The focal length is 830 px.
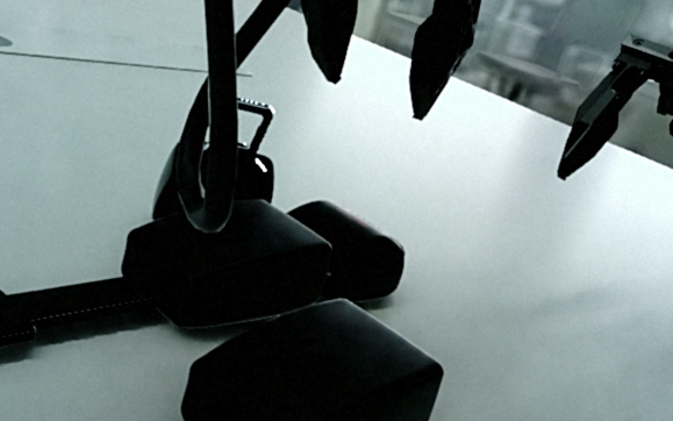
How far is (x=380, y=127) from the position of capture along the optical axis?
73.2 cm

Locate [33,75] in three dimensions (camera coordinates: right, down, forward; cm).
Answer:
(-21.0, -9.4, 56.2)

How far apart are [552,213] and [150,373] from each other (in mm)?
423

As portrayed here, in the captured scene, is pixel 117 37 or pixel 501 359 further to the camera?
pixel 117 37

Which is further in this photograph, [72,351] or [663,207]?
[663,207]

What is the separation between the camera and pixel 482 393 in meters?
0.340

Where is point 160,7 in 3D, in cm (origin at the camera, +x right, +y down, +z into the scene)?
(-21.1, -24.5, 98.6)

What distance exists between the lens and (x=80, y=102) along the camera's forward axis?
0.535 metres

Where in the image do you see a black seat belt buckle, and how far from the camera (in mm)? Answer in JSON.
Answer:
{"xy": [328, 406], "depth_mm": 242}

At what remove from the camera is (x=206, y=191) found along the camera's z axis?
133mm

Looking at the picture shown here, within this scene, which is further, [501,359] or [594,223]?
[594,223]

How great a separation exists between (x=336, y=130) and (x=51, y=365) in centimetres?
43.3

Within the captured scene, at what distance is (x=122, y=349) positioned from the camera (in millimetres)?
287

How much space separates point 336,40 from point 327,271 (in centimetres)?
9.9

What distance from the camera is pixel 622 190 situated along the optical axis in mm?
787

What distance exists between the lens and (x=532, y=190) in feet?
2.243

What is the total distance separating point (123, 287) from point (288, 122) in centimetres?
36.0

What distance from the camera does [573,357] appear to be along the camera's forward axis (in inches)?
15.76
